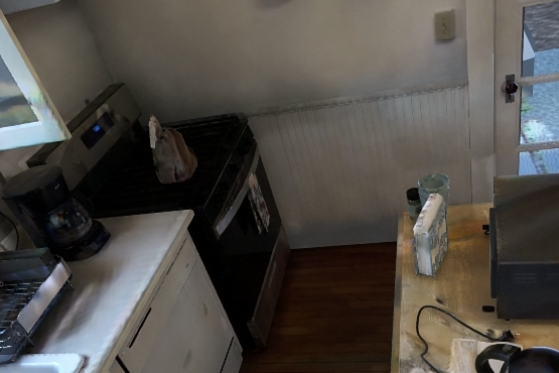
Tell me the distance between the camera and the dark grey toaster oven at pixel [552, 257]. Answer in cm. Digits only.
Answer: 111
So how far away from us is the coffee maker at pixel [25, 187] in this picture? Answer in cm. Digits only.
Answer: 175
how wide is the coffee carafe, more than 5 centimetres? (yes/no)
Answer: yes
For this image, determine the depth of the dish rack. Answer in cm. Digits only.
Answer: 157
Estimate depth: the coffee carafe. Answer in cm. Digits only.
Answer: 184
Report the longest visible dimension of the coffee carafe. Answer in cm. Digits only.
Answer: 21
